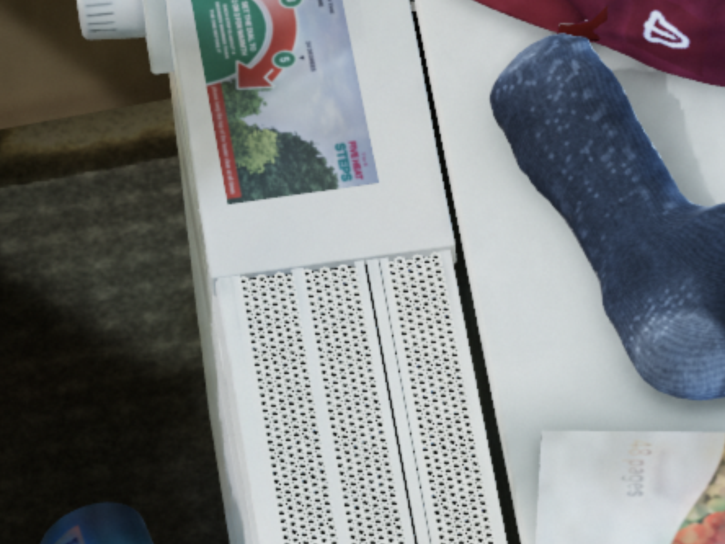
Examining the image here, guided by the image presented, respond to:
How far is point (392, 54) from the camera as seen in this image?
333.6 cm

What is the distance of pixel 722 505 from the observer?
9.526 feet

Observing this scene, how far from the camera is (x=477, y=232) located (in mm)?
3026

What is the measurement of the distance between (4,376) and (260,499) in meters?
0.880

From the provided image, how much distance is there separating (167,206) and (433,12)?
98.3 centimetres

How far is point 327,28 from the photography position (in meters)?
3.351

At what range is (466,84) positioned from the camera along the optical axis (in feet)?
10.135

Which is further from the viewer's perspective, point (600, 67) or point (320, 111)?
point (320, 111)

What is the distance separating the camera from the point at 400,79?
3325 mm

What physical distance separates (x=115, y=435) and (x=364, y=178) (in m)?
0.723

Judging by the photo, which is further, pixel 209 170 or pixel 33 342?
pixel 33 342

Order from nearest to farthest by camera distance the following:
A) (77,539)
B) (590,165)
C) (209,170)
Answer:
(590,165), (209,170), (77,539)

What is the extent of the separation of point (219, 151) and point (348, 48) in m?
0.094

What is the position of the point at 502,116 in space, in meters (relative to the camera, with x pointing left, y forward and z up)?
(-0.065, 3.056, 0.072)

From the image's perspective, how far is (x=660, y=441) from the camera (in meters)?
2.930

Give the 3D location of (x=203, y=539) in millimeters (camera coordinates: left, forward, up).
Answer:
(95, 3914, -160)

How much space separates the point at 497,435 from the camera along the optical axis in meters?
3.191

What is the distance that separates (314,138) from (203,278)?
14.9 centimetres

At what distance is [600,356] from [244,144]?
1.255 feet

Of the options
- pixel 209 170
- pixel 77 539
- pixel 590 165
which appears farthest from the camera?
pixel 77 539

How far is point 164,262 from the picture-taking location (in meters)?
4.059

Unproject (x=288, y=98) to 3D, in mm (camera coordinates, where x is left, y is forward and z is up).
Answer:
(38, 3319, 88)
